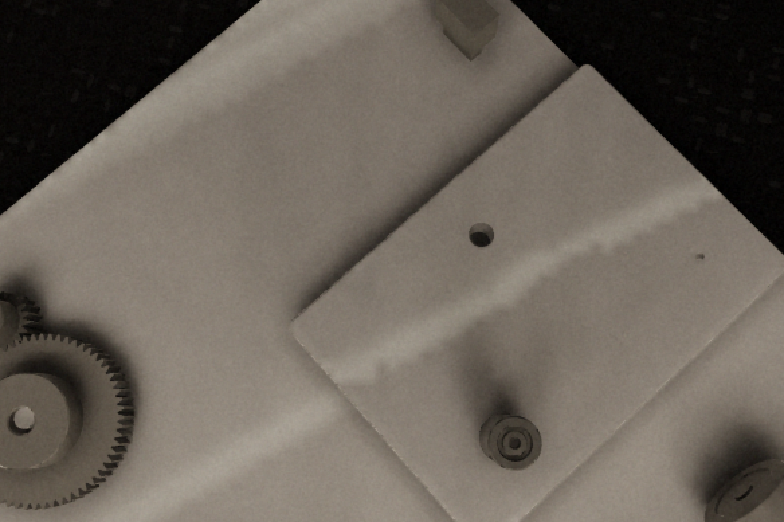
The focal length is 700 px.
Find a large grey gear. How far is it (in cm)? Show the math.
Pixel: (100, 415)
Edges: (43, 334), (43, 509)
Apparent size = 509 - 334 = 175 px
Real size ~ 6.3 cm
Distance from the camera = focal length * real size / apparent size = 700 * 6.3 / 175 = 25.2 cm
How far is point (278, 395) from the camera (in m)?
0.262
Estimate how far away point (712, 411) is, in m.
0.257
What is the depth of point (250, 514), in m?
0.256
